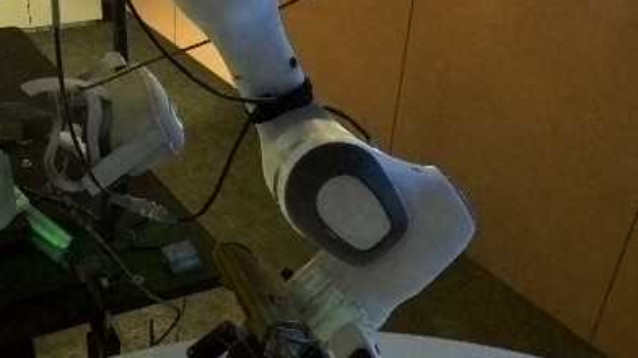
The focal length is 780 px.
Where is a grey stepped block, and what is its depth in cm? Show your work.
Position in the image: (183, 261)
Edges: (164, 262), (195, 252)
Apparent size = sqrt((195 - 164)^2 + (262 - 252)^2) = 33 px
Actual size: about 4.5 cm
Depth = focal length * actual size / apparent size = 780 * 4.5 / 33 = 106.4 cm
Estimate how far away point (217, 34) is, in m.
0.68
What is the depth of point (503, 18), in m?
2.10
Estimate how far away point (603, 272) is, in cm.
200.7
